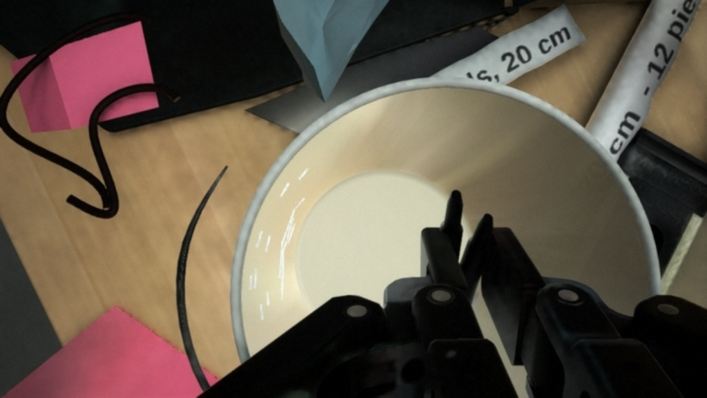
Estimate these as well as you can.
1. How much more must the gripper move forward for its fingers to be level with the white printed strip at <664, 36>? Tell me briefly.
Looks like 0.10 m.
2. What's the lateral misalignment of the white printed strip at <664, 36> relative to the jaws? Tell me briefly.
0.10 m right, more or less.
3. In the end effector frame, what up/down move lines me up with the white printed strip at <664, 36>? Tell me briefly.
Moving 0.05 m up aligns it.
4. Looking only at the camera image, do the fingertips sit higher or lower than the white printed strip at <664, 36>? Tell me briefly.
In the camera image, the fingertips appear lower than the white printed strip at <664, 36>.
